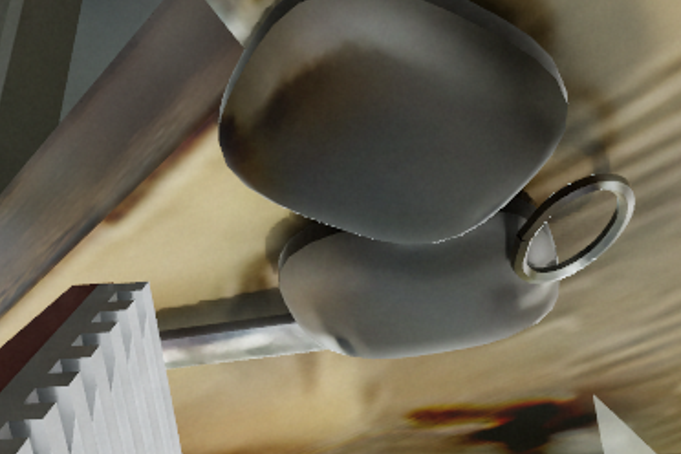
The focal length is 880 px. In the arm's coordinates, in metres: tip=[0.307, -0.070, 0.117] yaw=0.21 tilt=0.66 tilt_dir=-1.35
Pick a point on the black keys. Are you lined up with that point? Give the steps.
Black keys: pixel (383, 163)
Spot straight below the gripper: (431, 181)
Gap right in the image ≈ -0.003 m
Gap up in the image ≈ 0.003 m
Image right, in the arm's axes = (cos(yaw), sin(yaw)) = (cos(0.21), sin(0.21)) = (0.978, 0.208)
Image up, in the arm's axes = (-sin(yaw), cos(yaw)) = (-0.208, 0.978)
Move = gap right * image right + gap up * image up = -0.003 * (0.978, 0.208) + 0.003 * (-0.208, 0.978) = (-0.004, 0.002) m
Goal = tip + move = (0.307, -0.070) + (-0.004, 0.002) = (0.303, -0.068) m
Distance to move = sqrt((-0.004)^2 + 0.002^2) = 0.004 m
Lined up (within 0.02 m)? 0.004 < 0.02, so yes
